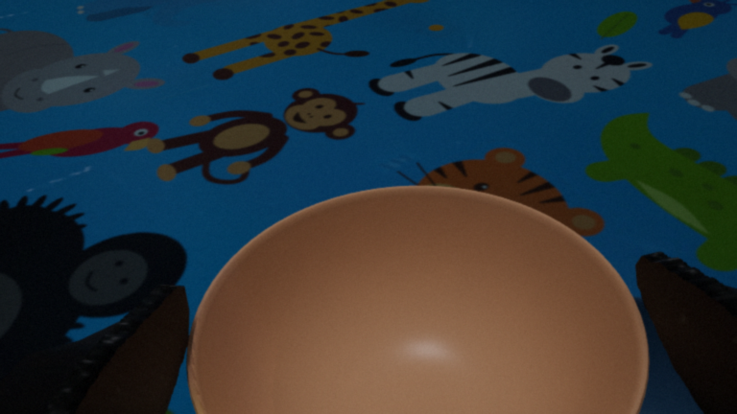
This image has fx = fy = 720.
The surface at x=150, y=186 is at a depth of 39.6 cm.
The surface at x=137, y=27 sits 57.3 cm from the camera.
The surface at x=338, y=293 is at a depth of 15.9 cm.
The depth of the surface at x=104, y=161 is 41.9 cm.
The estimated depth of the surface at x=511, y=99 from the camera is 44.8 cm.
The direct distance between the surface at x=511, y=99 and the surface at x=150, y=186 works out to 22.3 cm.
